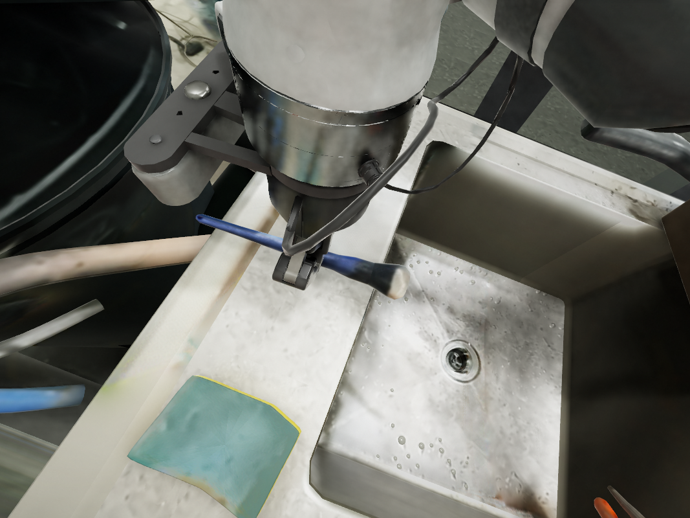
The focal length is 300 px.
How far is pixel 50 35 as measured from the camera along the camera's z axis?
0.367 m

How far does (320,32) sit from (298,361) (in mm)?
289

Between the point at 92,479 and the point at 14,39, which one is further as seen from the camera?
the point at 14,39

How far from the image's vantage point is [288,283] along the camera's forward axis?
232 mm

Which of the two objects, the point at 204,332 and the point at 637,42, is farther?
the point at 204,332

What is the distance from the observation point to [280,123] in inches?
4.82

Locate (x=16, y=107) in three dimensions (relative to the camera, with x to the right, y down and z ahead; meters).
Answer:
(-0.333, -0.155, 0.330)

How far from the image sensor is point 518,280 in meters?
0.699

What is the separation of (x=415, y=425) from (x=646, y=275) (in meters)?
0.521

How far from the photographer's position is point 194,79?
187mm

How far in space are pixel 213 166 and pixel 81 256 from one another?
27.5 centimetres

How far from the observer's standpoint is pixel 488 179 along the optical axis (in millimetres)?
503

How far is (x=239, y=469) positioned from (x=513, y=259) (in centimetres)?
64.6

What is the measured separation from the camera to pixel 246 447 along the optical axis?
0.838ft

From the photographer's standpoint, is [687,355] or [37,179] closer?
[37,179]

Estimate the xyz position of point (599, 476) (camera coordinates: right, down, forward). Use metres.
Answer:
(0.430, 0.366, 0.473)

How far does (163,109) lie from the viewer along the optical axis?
175 mm
